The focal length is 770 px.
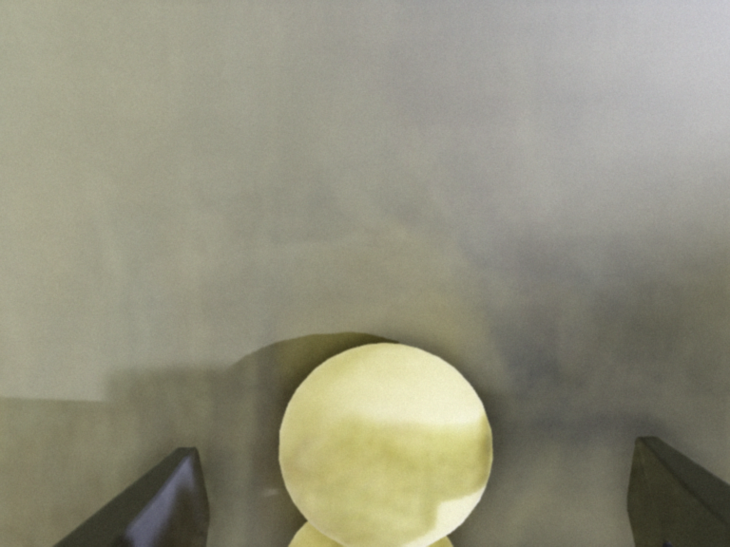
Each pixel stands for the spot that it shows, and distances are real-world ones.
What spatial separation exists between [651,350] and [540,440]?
0.025 meters

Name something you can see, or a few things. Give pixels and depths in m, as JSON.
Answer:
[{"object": "yellow dough ball", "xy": [351, 474], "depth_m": 0.104}]

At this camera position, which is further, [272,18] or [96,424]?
[96,424]

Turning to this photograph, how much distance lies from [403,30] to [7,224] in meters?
0.065

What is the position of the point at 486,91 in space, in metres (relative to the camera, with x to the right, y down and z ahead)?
(0.016, -0.025, 0.104)

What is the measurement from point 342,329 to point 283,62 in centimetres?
4.3

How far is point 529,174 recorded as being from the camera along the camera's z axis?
0.110 meters

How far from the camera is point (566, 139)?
10.7 centimetres

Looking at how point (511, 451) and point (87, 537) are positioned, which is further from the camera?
point (511, 451)

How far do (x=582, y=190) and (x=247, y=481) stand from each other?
0.253ft

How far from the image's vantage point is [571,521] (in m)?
0.142

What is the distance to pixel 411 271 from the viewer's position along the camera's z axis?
11.8 cm

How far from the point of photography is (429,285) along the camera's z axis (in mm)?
119

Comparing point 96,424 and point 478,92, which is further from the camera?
point 96,424

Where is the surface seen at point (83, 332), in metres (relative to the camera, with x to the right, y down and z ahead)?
(-0.045, 0.010, 0.124)

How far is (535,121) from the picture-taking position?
0.349ft

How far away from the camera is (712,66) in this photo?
0.336ft

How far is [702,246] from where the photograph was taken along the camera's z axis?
0.115 metres
